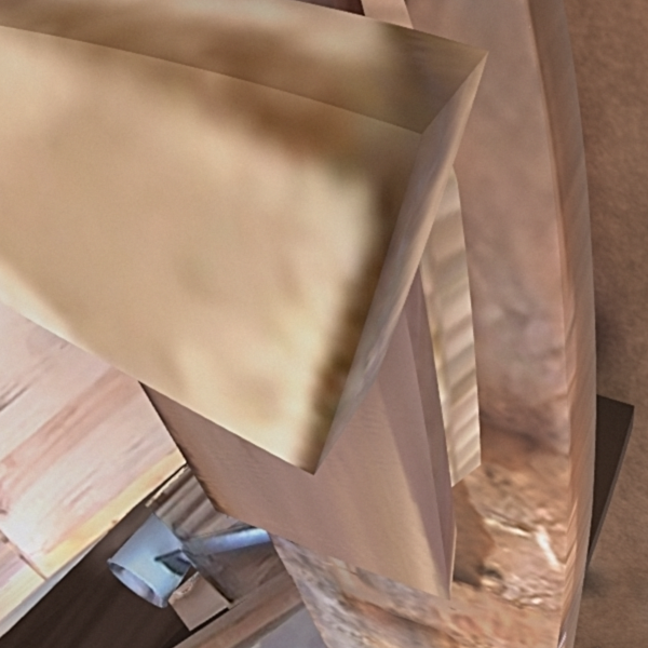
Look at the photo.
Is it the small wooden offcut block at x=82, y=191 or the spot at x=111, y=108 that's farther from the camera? The small wooden offcut block at x=82, y=191
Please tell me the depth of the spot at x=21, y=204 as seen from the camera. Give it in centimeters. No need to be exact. Around 15 cm
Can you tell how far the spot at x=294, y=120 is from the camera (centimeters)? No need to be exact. Around 10 cm
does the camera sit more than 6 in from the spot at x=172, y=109 No
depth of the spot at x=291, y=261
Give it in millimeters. Around 121 mm
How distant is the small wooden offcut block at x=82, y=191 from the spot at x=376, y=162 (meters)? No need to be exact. Around 0.07 m
